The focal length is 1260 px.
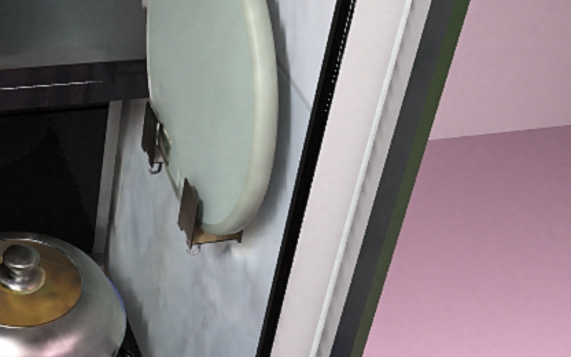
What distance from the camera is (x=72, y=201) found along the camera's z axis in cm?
176.2

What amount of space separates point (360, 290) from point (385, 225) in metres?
0.097

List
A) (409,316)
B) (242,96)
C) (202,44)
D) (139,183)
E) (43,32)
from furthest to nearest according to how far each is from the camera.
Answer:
(409,316), (139,183), (43,32), (202,44), (242,96)

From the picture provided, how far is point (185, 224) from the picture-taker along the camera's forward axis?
4.403 feet

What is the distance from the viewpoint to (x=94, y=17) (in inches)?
59.58

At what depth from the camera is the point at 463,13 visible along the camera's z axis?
1.082m

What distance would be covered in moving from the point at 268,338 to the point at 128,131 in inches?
19.53

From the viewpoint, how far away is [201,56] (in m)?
1.278

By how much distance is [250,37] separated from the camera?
1.152 meters

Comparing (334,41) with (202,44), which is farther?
(202,44)

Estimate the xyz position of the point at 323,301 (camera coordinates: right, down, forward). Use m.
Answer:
(0.039, 0.128, 1.317)

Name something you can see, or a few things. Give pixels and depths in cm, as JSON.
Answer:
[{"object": "steel wok lid", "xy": [62, 330], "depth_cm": 148.2}, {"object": "round cutting board", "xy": [202, 127], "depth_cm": 129.7}, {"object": "black range hood", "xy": [48, 22], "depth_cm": 148.7}]

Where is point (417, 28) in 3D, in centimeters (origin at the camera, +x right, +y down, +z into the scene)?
(11.7, -13.3, 112.0)

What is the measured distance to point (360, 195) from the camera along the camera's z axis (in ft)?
4.046

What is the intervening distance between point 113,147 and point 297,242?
0.556 metres

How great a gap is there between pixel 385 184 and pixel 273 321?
197 mm

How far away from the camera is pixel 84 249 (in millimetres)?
1832

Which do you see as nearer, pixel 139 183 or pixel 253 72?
pixel 253 72
